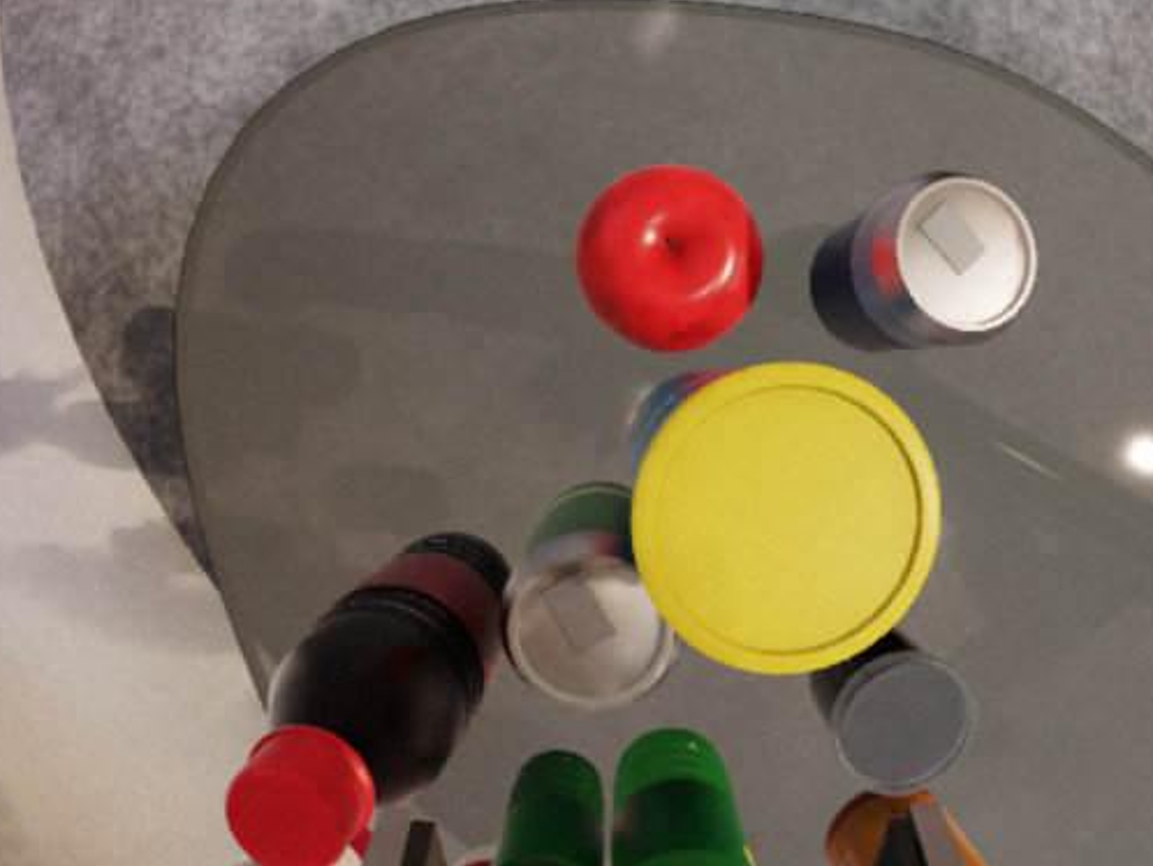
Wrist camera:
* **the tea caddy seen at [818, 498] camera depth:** 18 cm.
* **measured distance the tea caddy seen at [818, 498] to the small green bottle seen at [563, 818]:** 21 cm.
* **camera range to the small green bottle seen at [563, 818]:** 31 cm.
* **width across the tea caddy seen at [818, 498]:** 7 cm.
